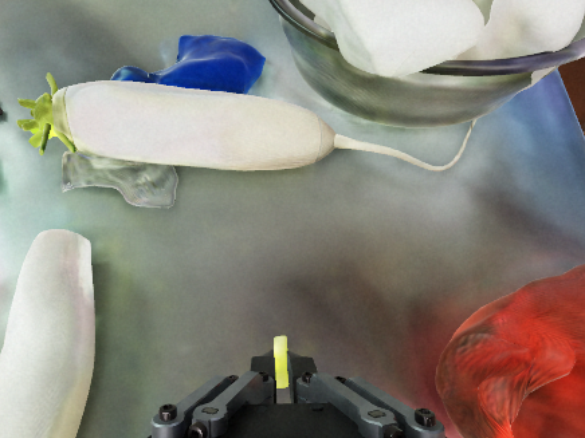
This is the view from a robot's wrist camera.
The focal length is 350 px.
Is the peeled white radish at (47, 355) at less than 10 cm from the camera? no
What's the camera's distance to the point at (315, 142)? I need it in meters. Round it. 0.32 m, roughly.
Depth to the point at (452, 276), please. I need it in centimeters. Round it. Looks like 31 cm.
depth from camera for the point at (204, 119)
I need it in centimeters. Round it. That's 29 cm.
